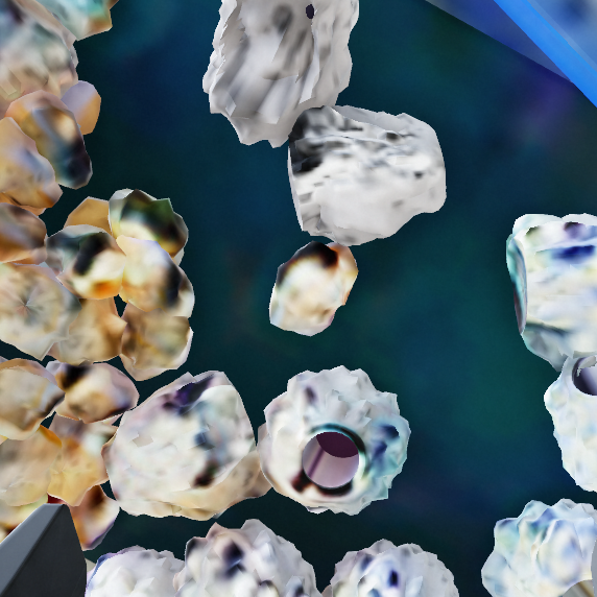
With a tolerance of 4.7cm, is the gripper pointed at point (22, 218)? Answer yes or no. Answer: No
Under 6cm from my fingertips to point (207, 470)? Answer yes or no. Answer: No
How far should I advance the hand so its fingertips are level with point (362, 392)? Answer in cm. Answer: 10.6cm
What's the left-right separation from the fingertips to point (362, 392)? Answer in cm. Answer: Right 0.5cm
What's the approach distance from the fingertips to point (22, 218)? Answer in cm. Answer: 12.2cm
